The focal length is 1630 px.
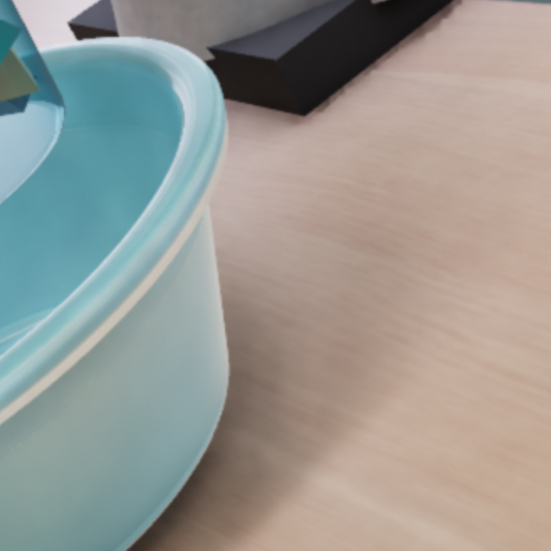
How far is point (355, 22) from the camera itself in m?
0.605

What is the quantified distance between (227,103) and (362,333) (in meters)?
0.202

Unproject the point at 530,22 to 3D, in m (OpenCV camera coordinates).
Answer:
(0.092, -0.092, 0.586)

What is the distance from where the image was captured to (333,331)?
47.7cm

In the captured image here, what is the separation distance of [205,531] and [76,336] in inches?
3.32

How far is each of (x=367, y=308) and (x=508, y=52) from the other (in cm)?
14.2

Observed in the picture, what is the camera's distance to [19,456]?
1.255 feet

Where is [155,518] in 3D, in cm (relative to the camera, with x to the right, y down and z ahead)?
(-3.1, 6.3, 43.2)

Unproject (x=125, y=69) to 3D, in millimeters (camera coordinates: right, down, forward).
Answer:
(-45, -61, 490)

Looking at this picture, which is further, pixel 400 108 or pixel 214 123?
pixel 400 108

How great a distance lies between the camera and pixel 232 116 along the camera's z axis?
635 mm

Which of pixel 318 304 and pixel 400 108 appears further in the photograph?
pixel 400 108

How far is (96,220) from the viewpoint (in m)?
0.531

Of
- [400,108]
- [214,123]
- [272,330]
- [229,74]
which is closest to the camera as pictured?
[214,123]

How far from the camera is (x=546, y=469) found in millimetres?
385

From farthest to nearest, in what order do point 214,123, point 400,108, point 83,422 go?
point 400,108 → point 214,123 → point 83,422

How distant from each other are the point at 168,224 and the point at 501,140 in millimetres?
173

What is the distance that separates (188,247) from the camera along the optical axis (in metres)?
0.418

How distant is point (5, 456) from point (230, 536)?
69 millimetres

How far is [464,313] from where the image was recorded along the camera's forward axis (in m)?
0.454

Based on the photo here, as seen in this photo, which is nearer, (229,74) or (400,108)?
(400,108)

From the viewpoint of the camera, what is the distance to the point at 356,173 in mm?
550
